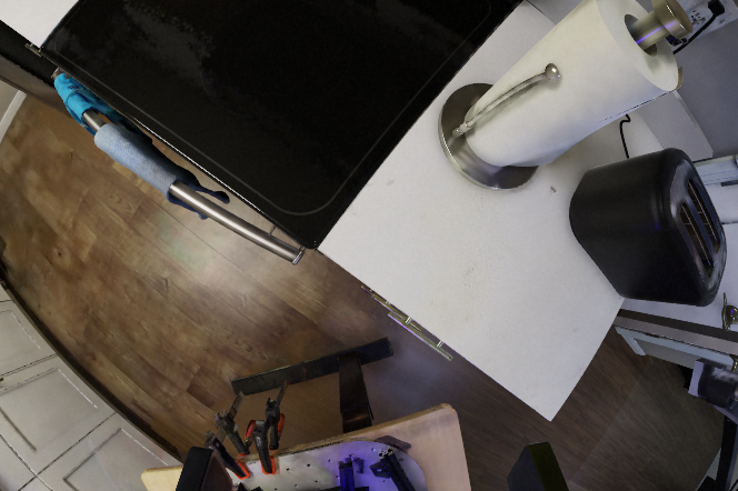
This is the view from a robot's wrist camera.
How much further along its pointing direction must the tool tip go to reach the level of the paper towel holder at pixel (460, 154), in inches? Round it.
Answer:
15 in
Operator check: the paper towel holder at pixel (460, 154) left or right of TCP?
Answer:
Right
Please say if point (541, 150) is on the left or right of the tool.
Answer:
Right
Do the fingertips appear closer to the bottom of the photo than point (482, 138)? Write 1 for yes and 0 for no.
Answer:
1
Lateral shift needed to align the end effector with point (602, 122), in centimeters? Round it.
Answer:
Right 23 cm
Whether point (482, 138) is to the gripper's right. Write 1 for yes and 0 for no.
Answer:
1
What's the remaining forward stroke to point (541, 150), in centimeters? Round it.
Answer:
32 cm
